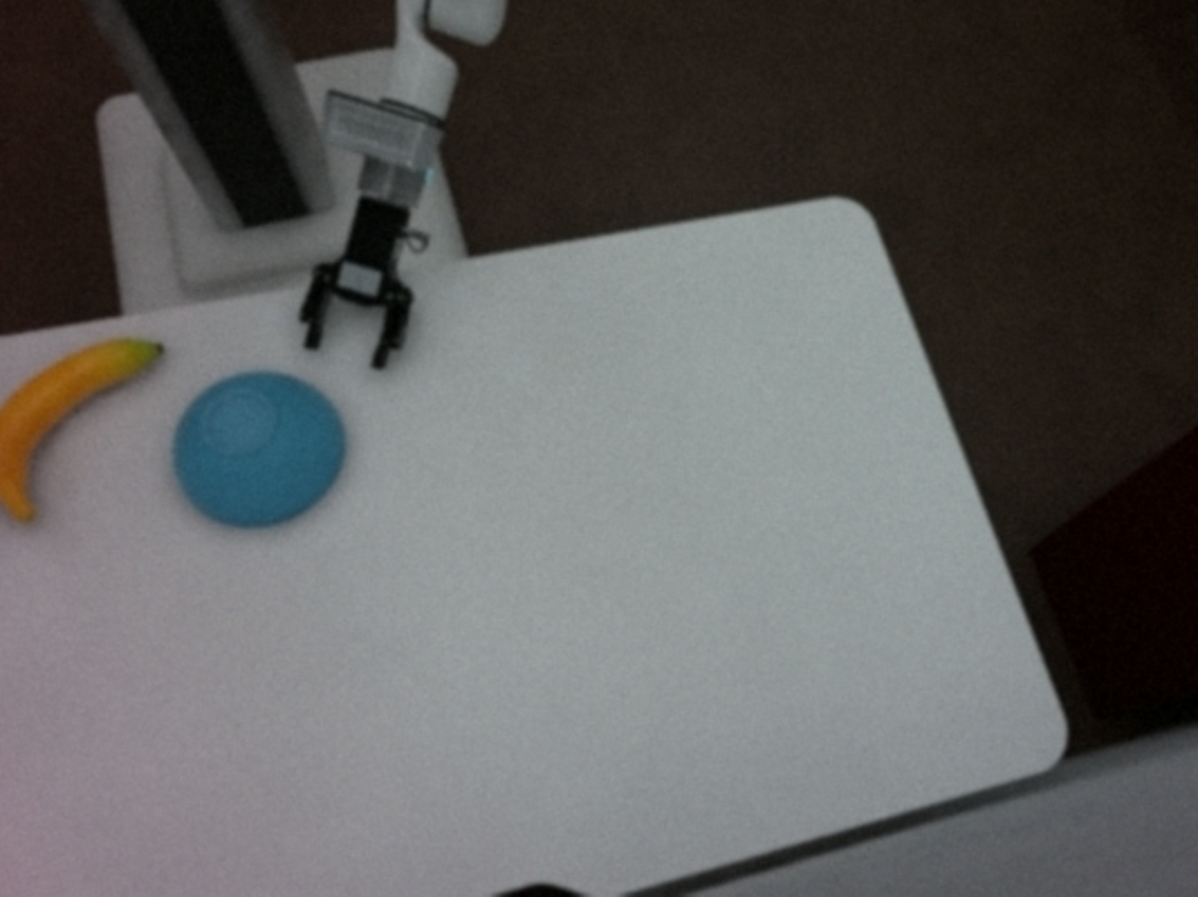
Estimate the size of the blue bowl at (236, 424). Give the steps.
Actual size ≈ 13.8 cm
Edges: (257, 370), (257, 528)
Size in the image = 528 - 370 = 158 px
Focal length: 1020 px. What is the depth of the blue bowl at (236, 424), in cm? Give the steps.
Distance from the camera = focal length · actual size / size in the image = 1020 · 13.8 / 158 = 89.1 cm
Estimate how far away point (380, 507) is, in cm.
90.6
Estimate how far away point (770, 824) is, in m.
0.83
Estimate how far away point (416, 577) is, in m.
0.88
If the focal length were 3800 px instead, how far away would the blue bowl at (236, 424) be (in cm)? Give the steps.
Distance from the camera = focal length · actual size / size in the image = 3800 · 13.8 / 158 = 331.9 cm
